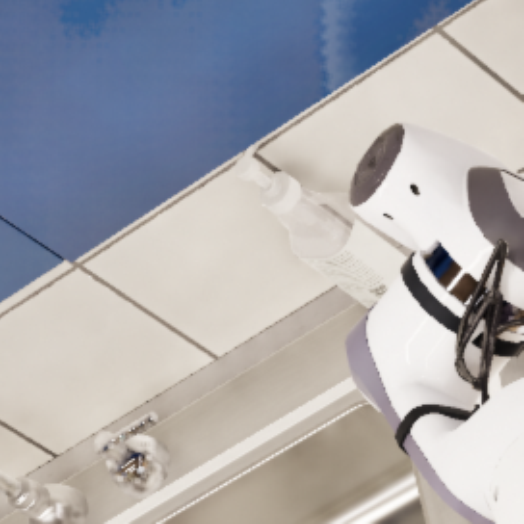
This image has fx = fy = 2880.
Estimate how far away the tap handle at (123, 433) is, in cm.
272.0
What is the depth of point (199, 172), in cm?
197.1
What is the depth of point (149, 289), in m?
2.635
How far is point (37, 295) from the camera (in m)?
2.631
